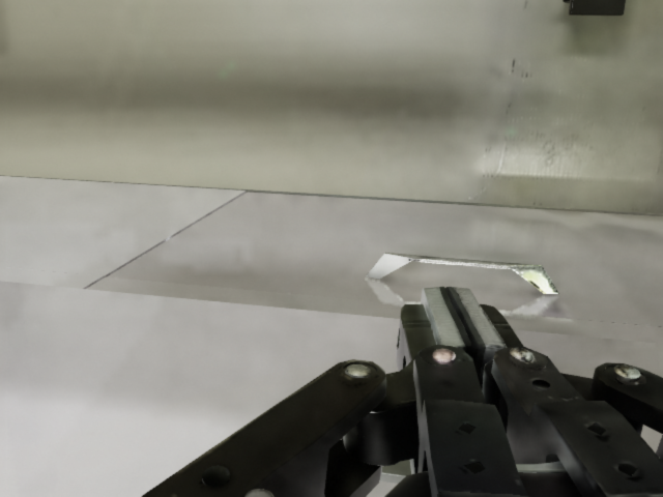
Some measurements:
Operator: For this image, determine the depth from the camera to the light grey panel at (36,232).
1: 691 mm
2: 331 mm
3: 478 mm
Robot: 1
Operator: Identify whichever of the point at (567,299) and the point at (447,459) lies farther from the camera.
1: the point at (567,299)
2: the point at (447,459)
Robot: 1
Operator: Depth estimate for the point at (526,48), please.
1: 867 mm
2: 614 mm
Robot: 1
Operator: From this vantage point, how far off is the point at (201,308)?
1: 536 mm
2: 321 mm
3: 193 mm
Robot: 2
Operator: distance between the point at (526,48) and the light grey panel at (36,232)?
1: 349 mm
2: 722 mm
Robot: 2
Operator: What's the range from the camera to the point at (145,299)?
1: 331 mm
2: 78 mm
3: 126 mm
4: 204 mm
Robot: 1
